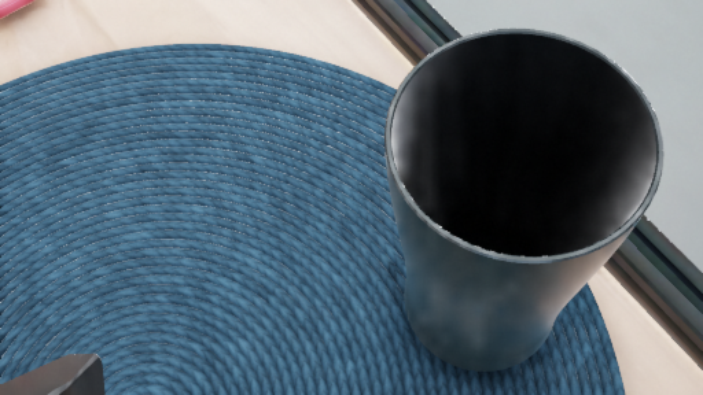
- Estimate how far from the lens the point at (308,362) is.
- Around 0.337m.
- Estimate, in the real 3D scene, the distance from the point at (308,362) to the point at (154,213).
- Around 0.099m.
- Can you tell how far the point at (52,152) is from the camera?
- Around 0.389m.
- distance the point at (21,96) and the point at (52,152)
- Around 0.039m.
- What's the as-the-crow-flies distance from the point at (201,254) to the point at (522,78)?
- Around 0.165m.
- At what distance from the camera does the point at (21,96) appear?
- Around 0.405m.
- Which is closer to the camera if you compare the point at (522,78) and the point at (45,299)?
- The point at (522,78).
